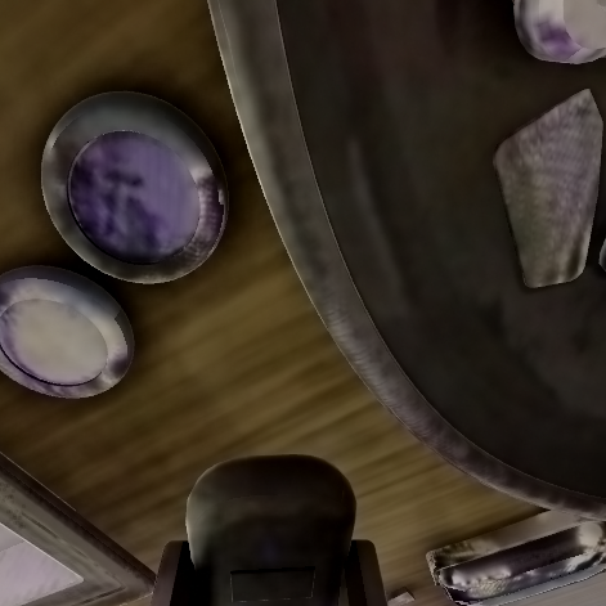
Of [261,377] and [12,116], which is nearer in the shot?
[12,116]

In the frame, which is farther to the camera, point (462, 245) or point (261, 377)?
point (261, 377)

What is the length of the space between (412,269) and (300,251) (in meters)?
0.034

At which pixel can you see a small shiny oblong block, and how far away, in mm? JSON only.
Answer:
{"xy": [490, 571], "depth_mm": 170}

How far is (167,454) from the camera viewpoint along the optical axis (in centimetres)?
14.4

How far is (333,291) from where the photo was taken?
0.221ft

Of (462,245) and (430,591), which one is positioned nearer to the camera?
(462,245)

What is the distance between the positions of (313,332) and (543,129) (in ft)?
0.217

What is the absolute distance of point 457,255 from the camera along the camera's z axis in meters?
0.098

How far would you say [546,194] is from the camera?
0.101m

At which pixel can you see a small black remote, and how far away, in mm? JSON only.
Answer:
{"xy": [238, 526], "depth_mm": 82}

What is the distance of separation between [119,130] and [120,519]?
13.1 centimetres

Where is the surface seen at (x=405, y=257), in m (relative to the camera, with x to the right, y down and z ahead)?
(0.018, -0.006, 0.089)

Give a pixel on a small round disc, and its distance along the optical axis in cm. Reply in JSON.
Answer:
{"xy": [160, 175], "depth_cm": 9.6}

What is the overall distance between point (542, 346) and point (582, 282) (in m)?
0.016

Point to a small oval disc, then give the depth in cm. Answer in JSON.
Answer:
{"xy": [84, 351], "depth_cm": 11.2}

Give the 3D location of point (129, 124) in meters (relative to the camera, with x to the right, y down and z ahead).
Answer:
(-0.033, -0.031, 0.092)

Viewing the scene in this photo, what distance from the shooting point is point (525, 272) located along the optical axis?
107mm

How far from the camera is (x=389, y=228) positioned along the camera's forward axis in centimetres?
8.5

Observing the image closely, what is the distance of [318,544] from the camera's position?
88 millimetres

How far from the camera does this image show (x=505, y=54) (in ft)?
0.295
